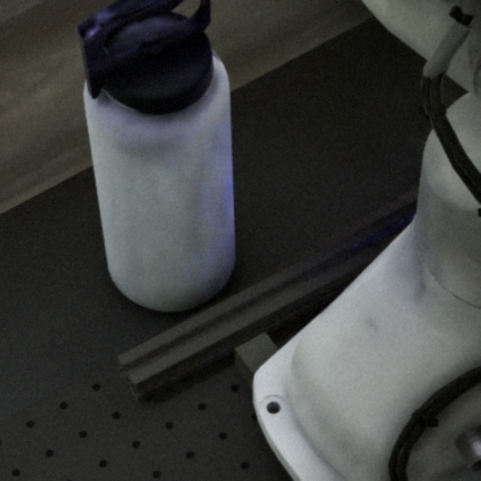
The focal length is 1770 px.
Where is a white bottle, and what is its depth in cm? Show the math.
Position in the image: (163, 235)
Edge pixels: (98, 194), (232, 174)
Span in the image = sqrt((232 - 98)^2 + (194 - 174)^2) = 135 px
Actual span ≈ 8.7 cm
Depth = focal length * actual span / span in the image = 1770 * 8.7 / 135 = 114.1 cm
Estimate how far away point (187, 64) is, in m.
1.042
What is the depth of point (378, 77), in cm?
131.1
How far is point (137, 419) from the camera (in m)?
1.165
